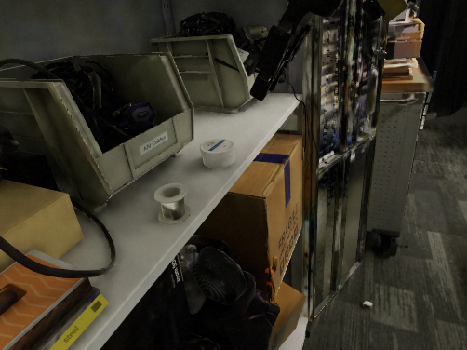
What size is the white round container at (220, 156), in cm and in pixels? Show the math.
Real span ≈ 5.3 cm
Edges: (200, 153), (234, 153)
Span in pixels = 234 - 200 = 34 px
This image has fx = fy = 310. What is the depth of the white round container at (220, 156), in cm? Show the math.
Depth = focal length · real span / span in pixels = 310 · 5.3 / 34 = 48.3 cm
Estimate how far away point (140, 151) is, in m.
0.427
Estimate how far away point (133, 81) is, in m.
0.532
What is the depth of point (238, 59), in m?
0.684
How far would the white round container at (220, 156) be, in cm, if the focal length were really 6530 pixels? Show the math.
Depth = focal length · real span / span in pixels = 6530 · 5.3 / 34 = 1017.9 cm
